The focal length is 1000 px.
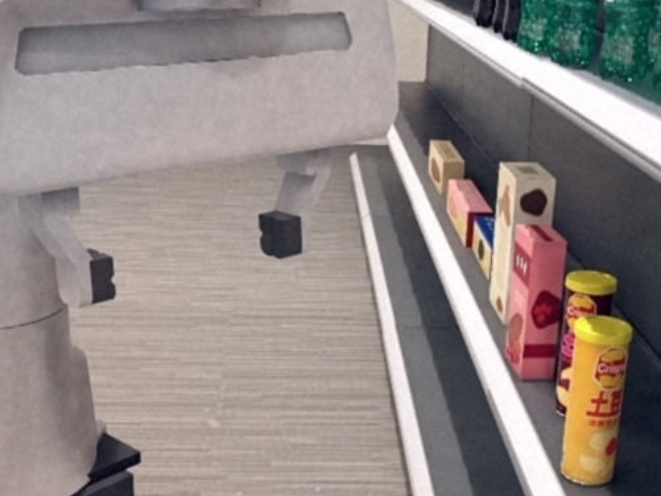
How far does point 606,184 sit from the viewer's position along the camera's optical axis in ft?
6.592

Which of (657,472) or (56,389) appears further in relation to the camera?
(657,472)

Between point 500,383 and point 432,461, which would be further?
point 432,461

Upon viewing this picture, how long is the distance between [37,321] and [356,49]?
405 mm

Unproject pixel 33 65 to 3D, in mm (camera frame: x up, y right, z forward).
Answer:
(60, -97, 332)

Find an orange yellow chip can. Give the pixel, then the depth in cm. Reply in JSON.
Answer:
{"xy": [597, 457], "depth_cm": 127.2}

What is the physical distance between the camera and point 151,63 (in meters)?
0.359

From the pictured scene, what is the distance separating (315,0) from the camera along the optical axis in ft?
1.305

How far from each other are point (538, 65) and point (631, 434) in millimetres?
548

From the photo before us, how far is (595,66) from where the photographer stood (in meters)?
1.542

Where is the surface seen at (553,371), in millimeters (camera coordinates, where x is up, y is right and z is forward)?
(-200, 361, 1614)

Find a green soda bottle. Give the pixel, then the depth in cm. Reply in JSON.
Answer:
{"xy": [626, 27], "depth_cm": 131.1}

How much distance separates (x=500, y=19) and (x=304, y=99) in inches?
66.44

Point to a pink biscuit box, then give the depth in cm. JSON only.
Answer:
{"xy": [537, 333], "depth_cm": 159.2}

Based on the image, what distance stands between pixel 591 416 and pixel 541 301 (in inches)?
13.55

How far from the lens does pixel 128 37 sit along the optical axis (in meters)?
0.352

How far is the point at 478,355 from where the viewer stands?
1.733m

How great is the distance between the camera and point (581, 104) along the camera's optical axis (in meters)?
1.170

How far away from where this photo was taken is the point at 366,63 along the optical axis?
1.380 ft

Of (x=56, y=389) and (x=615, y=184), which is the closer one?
(x=56, y=389)
